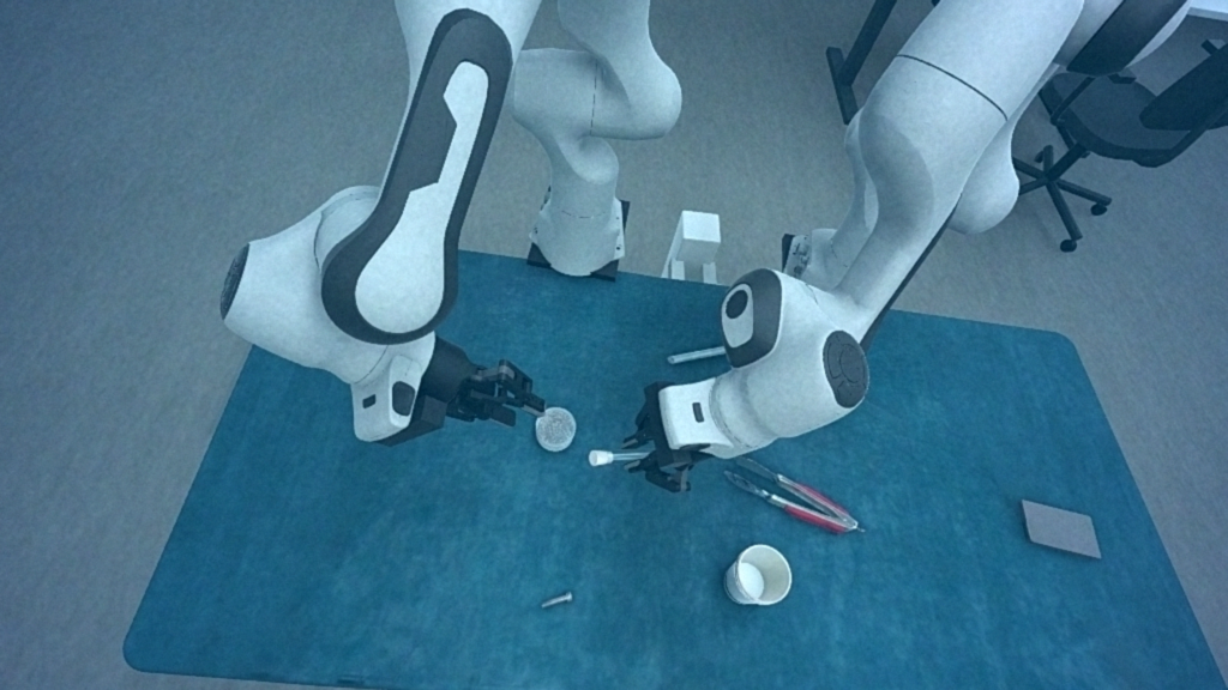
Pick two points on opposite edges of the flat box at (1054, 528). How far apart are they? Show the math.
True span ≈ 12.0 cm
Opposite edges: (1021, 520), (1095, 538)
Span in the image = sqrt((1095 - 1021)^2 + (538 - 520)^2) = 76 px
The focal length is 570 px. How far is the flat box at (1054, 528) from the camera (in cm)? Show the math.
Distance from the camera = focal length * true span / span in the image = 570 * 12.0 / 76 = 90.0 cm
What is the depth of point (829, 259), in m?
0.999
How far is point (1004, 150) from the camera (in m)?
0.730
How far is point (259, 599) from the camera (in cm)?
74.0
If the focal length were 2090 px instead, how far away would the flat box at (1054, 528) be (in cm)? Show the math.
Distance from the camera = focal length * true span / span in the image = 2090 * 12.0 / 76 = 330.0 cm
